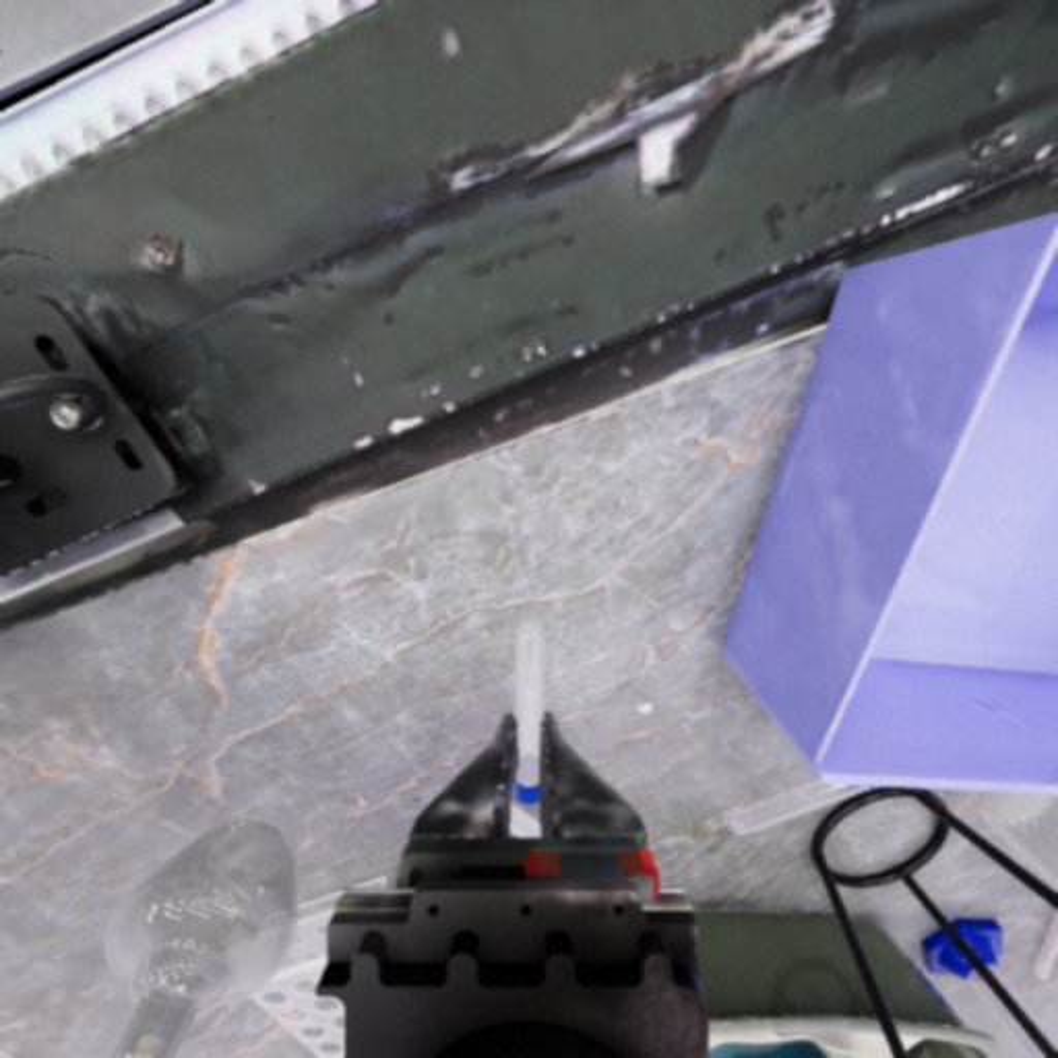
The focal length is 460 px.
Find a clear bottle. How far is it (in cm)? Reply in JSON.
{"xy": [209, 932], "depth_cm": 19.2}
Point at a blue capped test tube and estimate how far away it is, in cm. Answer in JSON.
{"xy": [523, 647], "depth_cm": 16.9}
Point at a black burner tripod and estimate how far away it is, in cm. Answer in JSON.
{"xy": [879, 1001], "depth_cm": 21.6}
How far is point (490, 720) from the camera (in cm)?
23.2
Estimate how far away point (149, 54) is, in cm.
13.9
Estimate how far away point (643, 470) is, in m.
0.193
